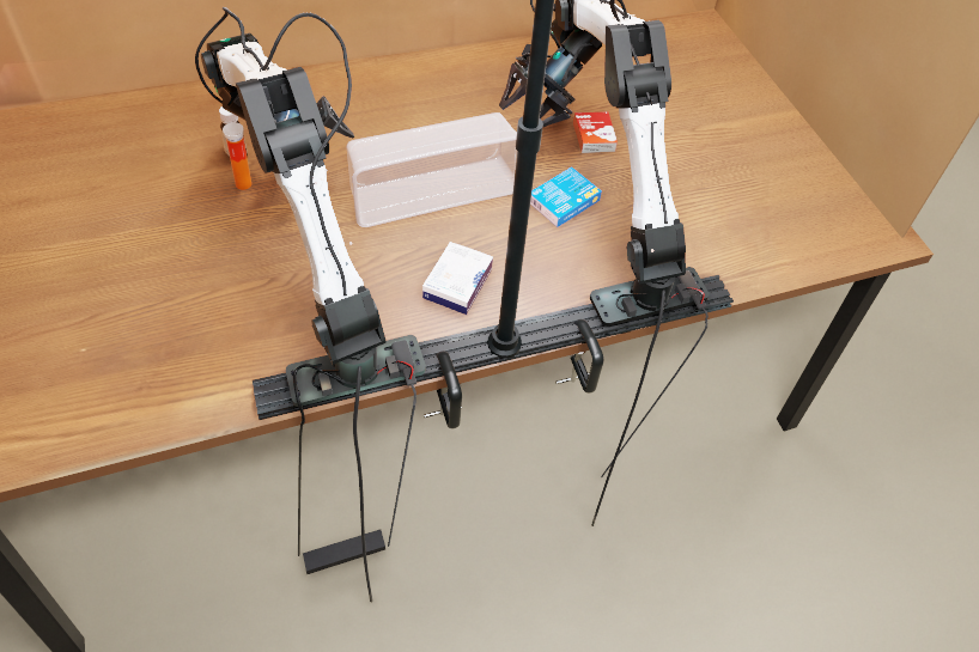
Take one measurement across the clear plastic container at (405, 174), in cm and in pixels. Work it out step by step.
True span ≈ 15.4 cm
Opposite edges: (426, 125), (442, 209)
Span in pixels = √((442 - 426)² + (209 - 125)²) = 86 px
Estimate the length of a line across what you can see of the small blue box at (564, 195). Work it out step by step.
True span ≈ 11.6 cm
Opposite edges: (539, 212), (589, 180)
Span in pixels = √((589 - 539)² + (212 - 180)²) = 59 px
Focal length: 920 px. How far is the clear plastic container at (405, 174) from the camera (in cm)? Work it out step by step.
Distance = focal length × true span / span in pixels = 920 × 15.4 / 86 = 164.7 cm
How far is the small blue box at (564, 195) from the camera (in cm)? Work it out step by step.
Distance = focal length × true span / span in pixels = 920 × 11.6 / 59 = 180.9 cm
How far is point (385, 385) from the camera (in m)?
1.412
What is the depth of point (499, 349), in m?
1.454
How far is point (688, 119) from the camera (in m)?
1.940
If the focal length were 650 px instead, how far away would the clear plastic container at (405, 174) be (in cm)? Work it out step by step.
Distance = focal length × true span / span in pixels = 650 × 15.4 / 86 = 116.4 cm
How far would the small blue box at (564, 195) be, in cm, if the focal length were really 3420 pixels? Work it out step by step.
Distance = focal length × true span / span in pixels = 3420 × 11.6 / 59 = 672.4 cm
